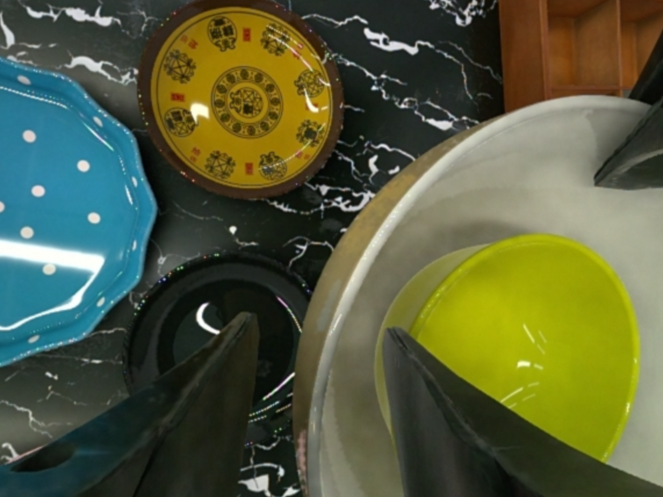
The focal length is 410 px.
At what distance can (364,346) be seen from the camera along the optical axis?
0.188 m

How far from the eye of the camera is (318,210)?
0.344 m

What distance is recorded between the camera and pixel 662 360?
18.7 cm

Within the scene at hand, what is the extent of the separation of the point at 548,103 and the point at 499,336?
0.125 meters

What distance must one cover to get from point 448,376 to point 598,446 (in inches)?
5.28

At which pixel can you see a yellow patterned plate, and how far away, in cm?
[240, 107], 31.4 cm

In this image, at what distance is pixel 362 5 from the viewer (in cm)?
34.4

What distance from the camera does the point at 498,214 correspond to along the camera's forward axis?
0.635ft

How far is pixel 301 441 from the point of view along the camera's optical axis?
0.104 m

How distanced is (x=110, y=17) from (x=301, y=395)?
0.313m

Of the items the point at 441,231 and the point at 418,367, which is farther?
the point at 441,231

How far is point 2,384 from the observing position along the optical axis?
28.1cm

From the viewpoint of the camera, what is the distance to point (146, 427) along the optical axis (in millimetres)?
62

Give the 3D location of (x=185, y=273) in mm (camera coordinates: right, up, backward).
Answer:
(-108, -18, -299)

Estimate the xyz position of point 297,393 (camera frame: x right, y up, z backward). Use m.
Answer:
(-0.009, -0.039, -0.110)

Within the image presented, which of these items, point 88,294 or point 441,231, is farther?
point 88,294

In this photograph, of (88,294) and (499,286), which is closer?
(499,286)

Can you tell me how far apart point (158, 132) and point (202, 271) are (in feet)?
0.345
